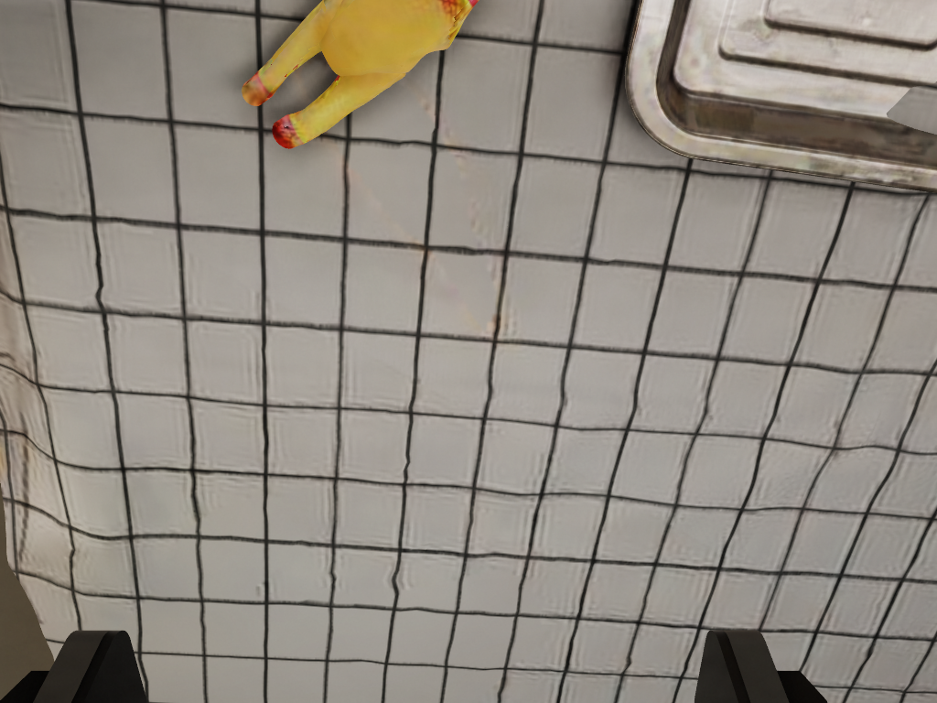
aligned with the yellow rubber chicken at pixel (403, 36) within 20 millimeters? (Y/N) N
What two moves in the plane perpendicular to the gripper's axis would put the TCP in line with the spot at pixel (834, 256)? Right: 181 millimeters, then down: 54 millimeters
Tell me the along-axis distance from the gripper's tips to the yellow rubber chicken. 247 millimeters
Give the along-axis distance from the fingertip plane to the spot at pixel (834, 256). 282 millimeters
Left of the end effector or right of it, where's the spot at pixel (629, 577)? Right
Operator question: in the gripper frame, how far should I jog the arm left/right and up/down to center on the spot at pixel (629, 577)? Right: 103 millimeters, then down: 260 millimeters
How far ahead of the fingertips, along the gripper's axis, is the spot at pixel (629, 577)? 284 millimeters
